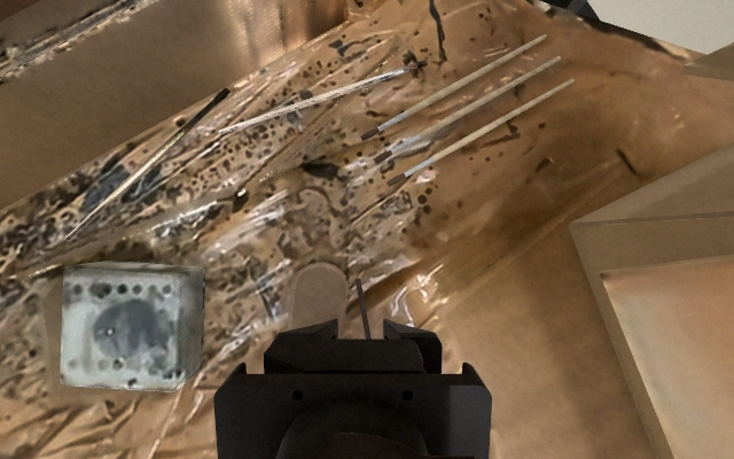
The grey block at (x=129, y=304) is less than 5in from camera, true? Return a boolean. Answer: False
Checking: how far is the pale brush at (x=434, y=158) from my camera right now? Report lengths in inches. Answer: 7.5in.
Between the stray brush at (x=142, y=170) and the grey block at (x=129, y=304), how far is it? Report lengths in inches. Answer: 4.2in.
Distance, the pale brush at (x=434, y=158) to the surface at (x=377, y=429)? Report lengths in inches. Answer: 6.9in.
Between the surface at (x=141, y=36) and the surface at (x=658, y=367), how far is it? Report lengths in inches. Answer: 12.5in.
